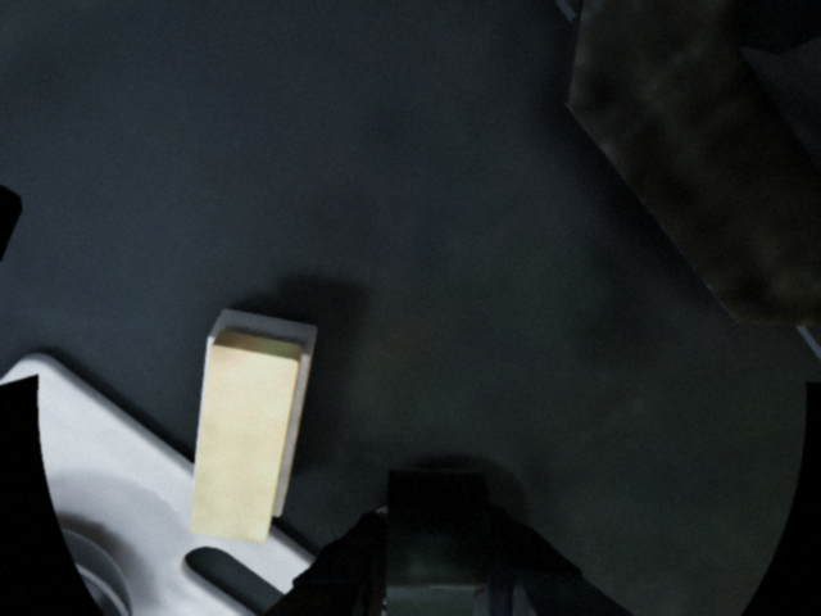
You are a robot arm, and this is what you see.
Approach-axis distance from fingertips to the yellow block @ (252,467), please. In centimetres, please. 6.3 cm.
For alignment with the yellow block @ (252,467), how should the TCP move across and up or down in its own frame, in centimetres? Left by 5.7 cm / down by 3.7 cm.
